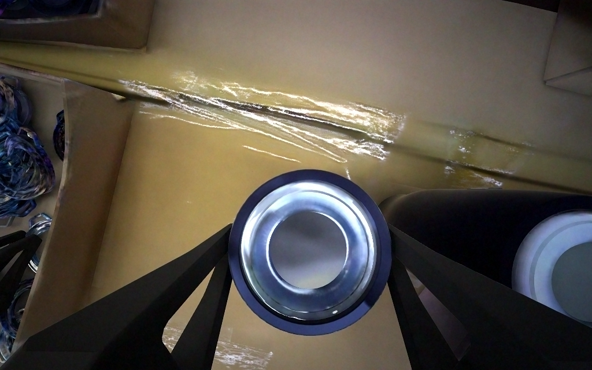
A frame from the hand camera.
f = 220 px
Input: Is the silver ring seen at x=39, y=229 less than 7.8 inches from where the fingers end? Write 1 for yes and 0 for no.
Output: 0
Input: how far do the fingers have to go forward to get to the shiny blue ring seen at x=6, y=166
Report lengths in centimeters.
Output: 13.3 centimeters
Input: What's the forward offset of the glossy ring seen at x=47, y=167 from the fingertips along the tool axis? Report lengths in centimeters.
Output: 12.5 centimeters
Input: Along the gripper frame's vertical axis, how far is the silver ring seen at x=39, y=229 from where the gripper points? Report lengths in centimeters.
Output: 10.2 centimeters down
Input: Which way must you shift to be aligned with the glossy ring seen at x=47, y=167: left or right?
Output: left
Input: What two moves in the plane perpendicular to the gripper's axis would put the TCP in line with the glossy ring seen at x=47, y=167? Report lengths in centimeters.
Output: 29.0 centimeters left, 2.7 centimeters down
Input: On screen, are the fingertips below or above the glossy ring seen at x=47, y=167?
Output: below
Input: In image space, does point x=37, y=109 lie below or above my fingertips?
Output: above
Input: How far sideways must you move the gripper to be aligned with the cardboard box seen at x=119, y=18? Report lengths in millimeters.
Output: 193 millimeters left
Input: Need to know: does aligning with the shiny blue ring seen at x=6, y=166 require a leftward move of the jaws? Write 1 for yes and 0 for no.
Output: 1
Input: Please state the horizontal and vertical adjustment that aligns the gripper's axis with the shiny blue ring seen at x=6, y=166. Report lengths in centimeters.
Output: 34.9 centimeters left, 2.9 centimeters down
